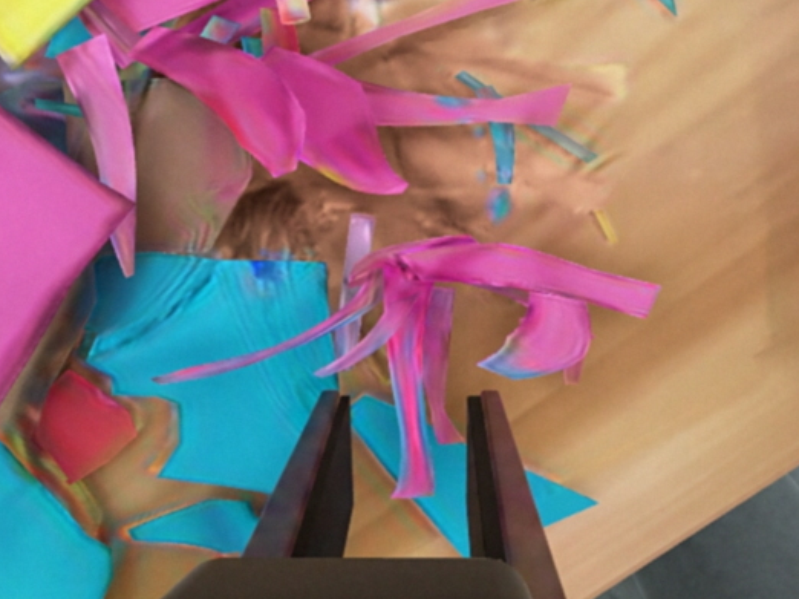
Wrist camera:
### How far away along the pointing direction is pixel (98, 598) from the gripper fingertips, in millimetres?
about 10 millimetres

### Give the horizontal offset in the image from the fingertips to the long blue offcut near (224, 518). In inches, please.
left by 2.1 inches

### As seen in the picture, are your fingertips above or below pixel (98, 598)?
above

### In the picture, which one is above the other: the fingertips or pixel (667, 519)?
the fingertips

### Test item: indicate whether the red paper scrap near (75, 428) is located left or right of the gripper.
left

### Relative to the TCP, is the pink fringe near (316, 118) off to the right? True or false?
false

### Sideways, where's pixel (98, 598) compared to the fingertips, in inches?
left by 3.3 inches

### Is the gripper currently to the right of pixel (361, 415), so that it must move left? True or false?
true

